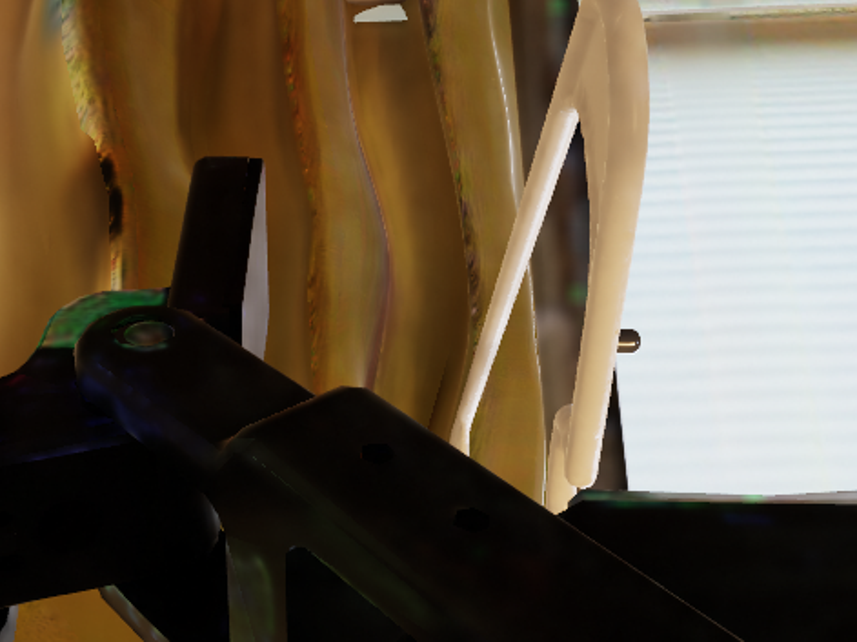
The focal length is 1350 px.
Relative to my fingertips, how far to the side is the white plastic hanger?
right 0.012 m
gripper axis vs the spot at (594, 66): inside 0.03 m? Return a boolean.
true
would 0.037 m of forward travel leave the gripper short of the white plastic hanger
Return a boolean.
true
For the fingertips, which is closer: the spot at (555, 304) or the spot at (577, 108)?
the spot at (577, 108)
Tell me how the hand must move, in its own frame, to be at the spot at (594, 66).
right 0.014 m, down 0.013 m, forward 0.082 m
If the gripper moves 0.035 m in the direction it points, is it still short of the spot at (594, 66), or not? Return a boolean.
true
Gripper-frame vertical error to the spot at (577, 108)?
down 0.025 m
